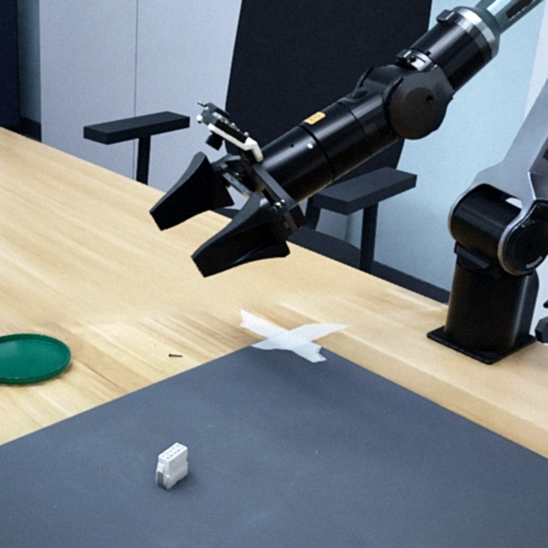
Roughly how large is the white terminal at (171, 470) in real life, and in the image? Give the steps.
Physical size: about 2.9 cm
Edges: (171, 446), (171, 486)
Apparent size = 486 - 446 = 40 px
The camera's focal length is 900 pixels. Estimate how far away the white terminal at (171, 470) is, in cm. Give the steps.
Distance = focal length * physical size / apparent size = 900 * 2.9 / 40 = 65.2 cm
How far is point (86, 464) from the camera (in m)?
0.684
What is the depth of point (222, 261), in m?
0.709
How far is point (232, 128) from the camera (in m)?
0.716
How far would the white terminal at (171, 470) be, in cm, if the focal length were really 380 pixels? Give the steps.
Distance = focal length * physical size / apparent size = 380 * 2.9 / 40 = 27.6 cm
